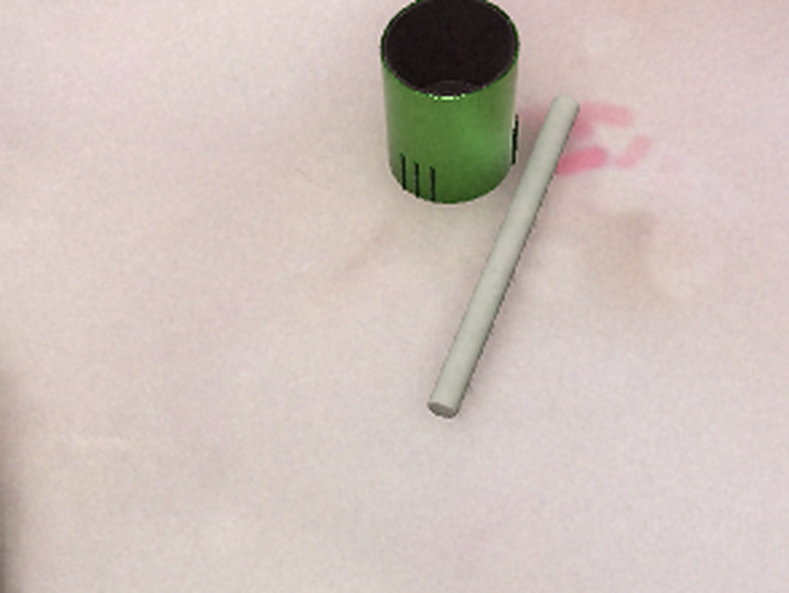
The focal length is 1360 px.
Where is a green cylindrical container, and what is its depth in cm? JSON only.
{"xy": [460, 68], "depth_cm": 37.2}
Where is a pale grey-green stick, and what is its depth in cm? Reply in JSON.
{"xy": [492, 293], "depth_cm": 35.2}
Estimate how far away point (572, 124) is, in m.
0.380
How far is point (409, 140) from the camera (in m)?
0.358
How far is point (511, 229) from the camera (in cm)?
36.0
